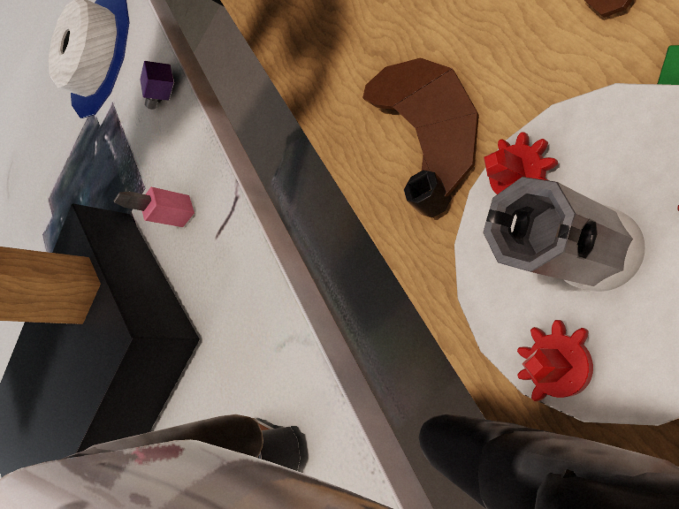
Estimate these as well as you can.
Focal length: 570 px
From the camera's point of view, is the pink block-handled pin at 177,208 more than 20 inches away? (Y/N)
N

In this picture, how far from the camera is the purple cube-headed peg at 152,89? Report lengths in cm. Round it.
About 37 centimeters

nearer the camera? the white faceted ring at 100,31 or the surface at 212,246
The surface at 212,246

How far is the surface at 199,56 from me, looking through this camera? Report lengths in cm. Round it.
About 189 centimeters

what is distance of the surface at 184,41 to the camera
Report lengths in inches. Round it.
About 16 inches

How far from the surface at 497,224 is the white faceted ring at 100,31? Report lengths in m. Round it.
About 0.39 meters

